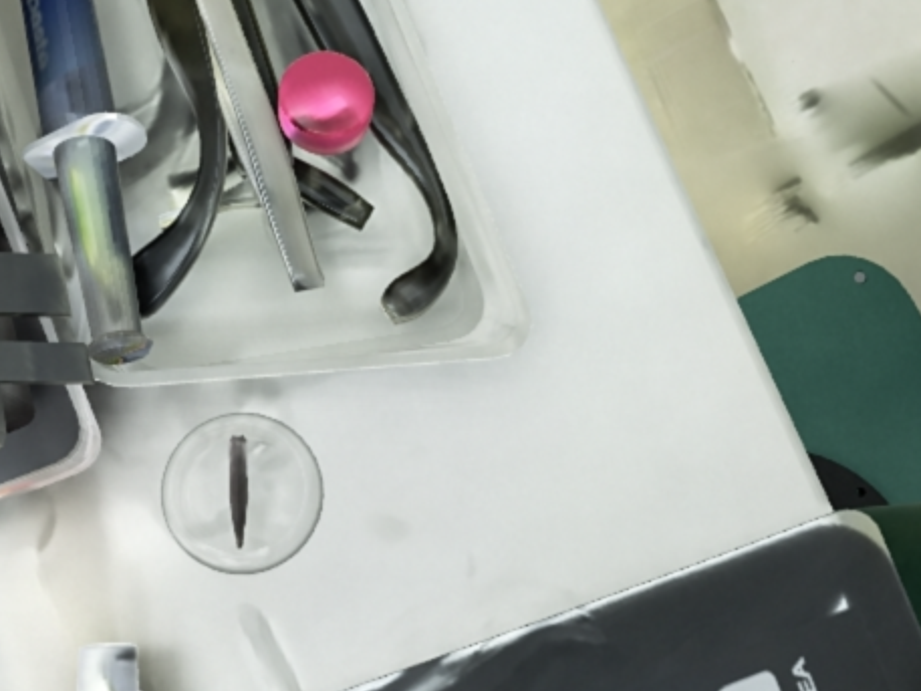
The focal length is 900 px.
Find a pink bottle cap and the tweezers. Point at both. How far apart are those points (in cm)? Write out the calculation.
Pink bottle cap: pixel (313, 105), depth ≈ 20.6 cm
Tweezers: pixel (230, 69), depth ≈ 20.6 cm
Difference across the image ≈ 2.1 cm
Depth difference = 20.6 − 20.6 = 0.0 cm
Straight-line distance = √(difference across the image² + depth difference²) = √(2.1² + 0.0²) = 2.1 cm
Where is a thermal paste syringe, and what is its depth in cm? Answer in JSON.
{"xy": [71, 35], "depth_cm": 20.3}
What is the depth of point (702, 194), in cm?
111.9
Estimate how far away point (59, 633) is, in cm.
20.9
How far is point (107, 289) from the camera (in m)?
0.195
